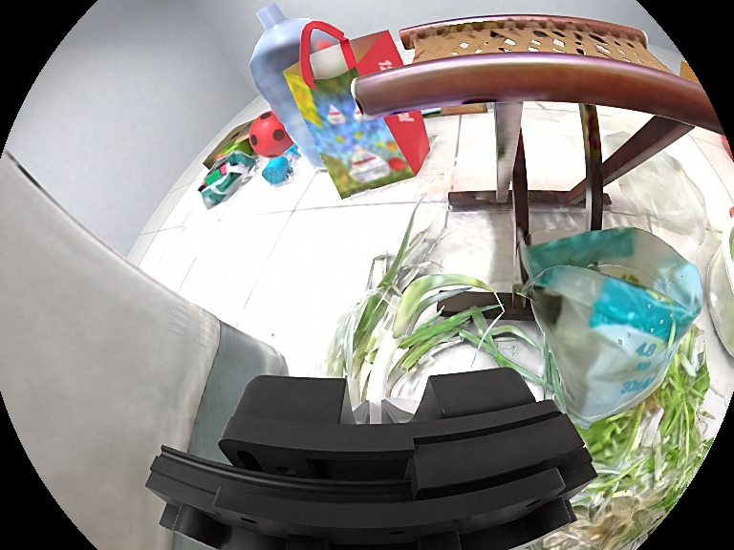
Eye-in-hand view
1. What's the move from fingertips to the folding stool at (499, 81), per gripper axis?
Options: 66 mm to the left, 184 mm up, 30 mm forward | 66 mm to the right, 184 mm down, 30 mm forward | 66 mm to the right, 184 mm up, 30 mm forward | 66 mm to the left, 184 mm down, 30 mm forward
66 mm to the right, 184 mm up, 30 mm forward
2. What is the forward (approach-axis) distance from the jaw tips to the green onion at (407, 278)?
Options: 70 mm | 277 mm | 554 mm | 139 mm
277 mm
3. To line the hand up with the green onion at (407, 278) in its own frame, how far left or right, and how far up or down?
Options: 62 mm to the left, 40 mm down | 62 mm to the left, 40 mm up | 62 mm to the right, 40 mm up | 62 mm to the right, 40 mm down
62 mm to the right, 40 mm down
